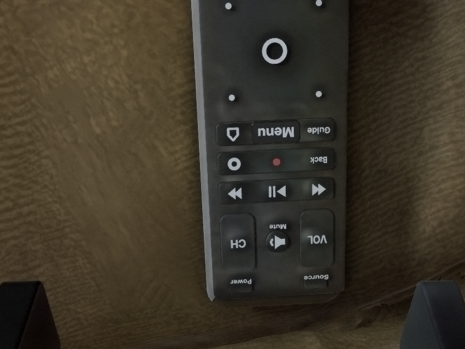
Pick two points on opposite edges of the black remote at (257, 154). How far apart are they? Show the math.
True span ≈ 4.5 cm
Opposite edges: (199, 154), (346, 154)
Span in the image = 346 - 199 = 147 px
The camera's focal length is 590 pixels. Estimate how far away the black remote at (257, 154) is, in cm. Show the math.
Depth = focal length * true span / span in the image = 590 * 4.5 / 147 = 18.1 cm
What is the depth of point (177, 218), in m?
0.203
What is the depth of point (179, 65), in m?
0.190
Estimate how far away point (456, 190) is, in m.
0.205
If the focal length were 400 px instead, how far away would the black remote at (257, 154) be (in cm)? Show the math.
Depth = focal length * true span / span in the image = 400 * 4.5 / 147 = 12.2 cm
